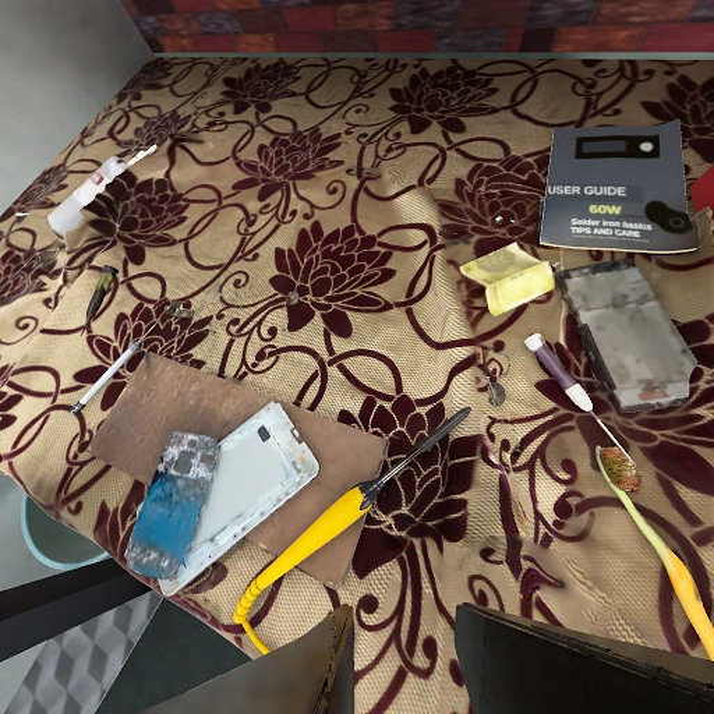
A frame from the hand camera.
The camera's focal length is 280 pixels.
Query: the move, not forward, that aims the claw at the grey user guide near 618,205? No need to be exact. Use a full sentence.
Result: Getting the TCP in line with the grey user guide takes 27 centimeters right and 20 centimeters up.
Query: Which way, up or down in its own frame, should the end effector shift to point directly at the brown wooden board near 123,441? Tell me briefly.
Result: The gripper should go down.
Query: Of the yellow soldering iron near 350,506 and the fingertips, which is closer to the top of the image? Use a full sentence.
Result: The yellow soldering iron near 350,506 is closer to the top edge than the fingertips.
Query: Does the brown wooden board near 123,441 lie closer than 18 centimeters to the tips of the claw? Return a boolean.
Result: False
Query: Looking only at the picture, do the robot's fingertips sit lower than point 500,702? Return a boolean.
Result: False.
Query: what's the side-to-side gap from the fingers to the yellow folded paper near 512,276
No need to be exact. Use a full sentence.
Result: Centering the tool tip on the yellow folded paper near 512,276 calls for a sideways translation of 15 centimeters right.
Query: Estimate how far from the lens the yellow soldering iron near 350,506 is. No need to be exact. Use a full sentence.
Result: The picture puts the yellow soldering iron near 350,506 at a depth of 21 centimeters.
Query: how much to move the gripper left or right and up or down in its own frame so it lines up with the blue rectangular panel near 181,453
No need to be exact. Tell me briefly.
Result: It's 17 centimeters left and 5 centimeters down.
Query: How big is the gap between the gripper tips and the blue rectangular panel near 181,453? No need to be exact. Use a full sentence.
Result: Right now, the blue rectangular panel near 181,453 is 26 centimeters from the gripper tips.
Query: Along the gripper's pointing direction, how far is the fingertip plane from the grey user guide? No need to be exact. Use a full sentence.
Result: Along where the gripper points, the separation between its tips and the grey user guide is 26 centimeters.
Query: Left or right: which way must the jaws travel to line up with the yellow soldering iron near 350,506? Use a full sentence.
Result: Relative to the gripper, the yellow soldering iron near 350,506 is on the left.
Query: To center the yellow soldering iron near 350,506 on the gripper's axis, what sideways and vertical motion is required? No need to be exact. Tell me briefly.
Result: The gripper should go 2 centimeters left and 7 centimeters down.
